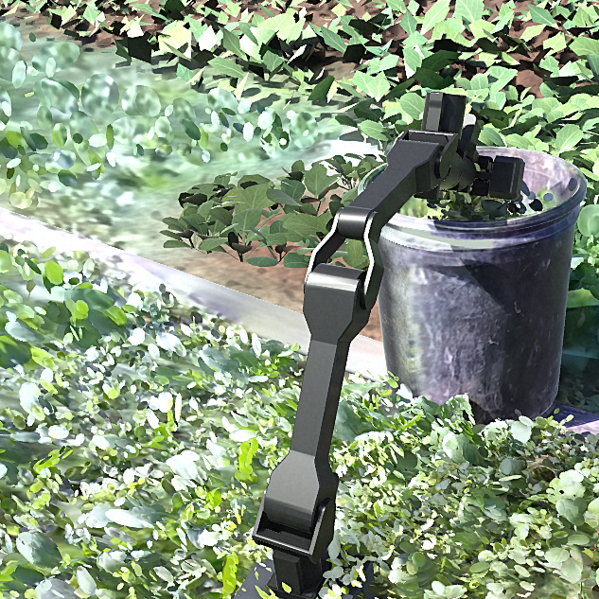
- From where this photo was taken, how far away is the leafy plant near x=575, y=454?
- 4.7 feet
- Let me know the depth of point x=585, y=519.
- 4.3 feet
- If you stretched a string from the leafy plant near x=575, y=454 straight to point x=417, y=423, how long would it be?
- 0.8 feet
